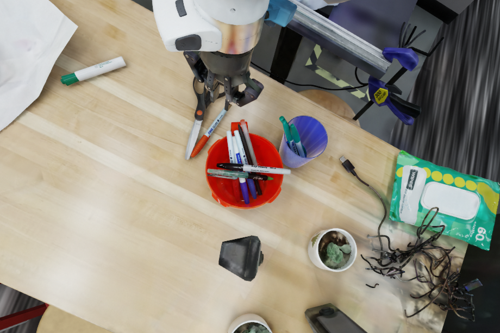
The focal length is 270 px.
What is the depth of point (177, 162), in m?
0.540
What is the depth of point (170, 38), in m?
0.308
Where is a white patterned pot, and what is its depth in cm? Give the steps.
Location: (339, 247)
Edge pixels: (307, 249), (357, 249)
Size in pixels = 357 - 307 = 50 px
Actual size: about 9.5 cm
Distance from the camera = focal length * actual size / size in pixels = 270 * 9.5 / 50 = 51.3 cm
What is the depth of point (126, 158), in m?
0.525
